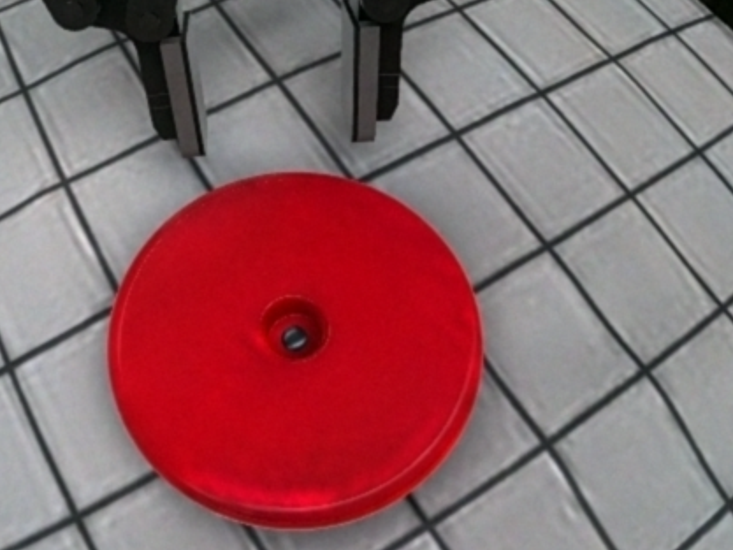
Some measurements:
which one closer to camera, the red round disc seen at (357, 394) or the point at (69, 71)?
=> the red round disc seen at (357, 394)
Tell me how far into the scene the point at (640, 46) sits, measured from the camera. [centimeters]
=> about 24.1 centimeters
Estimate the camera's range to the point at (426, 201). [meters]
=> about 0.204 meters
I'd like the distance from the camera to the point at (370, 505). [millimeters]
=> about 152 millimeters
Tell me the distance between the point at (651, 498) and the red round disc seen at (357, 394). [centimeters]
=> about 8.8 centimeters
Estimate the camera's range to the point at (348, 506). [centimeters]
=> about 15.1 centimeters
